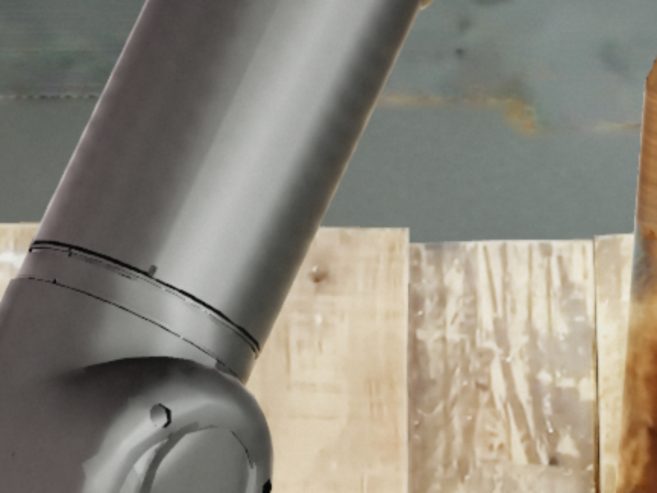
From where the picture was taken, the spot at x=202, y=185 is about 1.3 meters away.
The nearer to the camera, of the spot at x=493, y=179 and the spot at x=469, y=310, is the spot at x=469, y=310.
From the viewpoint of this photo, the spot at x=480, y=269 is 1.9 meters away.
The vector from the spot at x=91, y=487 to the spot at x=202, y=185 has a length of 0.1 meters.
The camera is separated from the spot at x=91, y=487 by 1.3 meters.
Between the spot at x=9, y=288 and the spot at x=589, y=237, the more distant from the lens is the spot at x=589, y=237.
